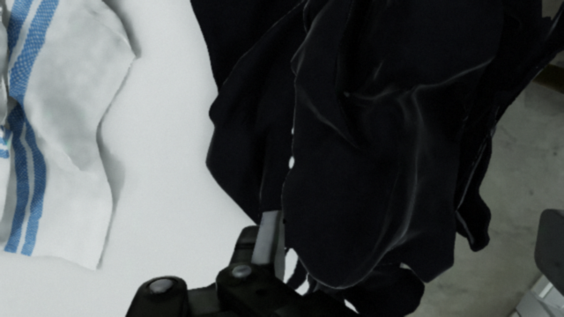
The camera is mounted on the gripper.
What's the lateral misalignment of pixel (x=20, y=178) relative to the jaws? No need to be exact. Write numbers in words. Left: twenty-eight centimetres.
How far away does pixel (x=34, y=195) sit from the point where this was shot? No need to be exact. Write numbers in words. Thirty-nine centimetres.
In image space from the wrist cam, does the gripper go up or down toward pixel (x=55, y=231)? Down.
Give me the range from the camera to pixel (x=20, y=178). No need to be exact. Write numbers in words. Thirty-eight centimetres.
